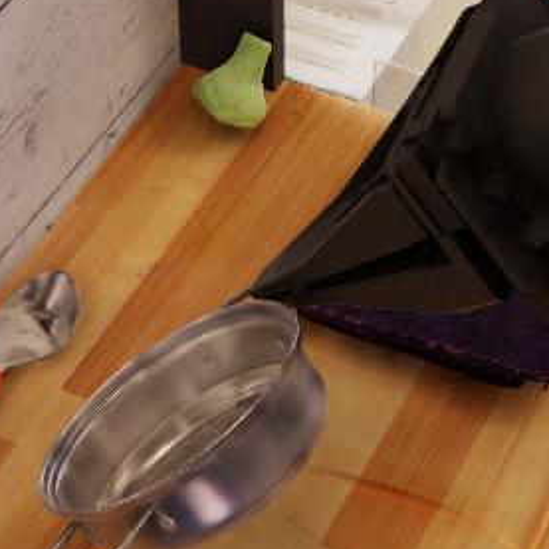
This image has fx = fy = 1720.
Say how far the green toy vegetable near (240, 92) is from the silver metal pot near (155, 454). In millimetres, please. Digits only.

206

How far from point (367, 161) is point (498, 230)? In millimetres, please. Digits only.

69

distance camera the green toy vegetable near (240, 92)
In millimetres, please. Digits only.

733

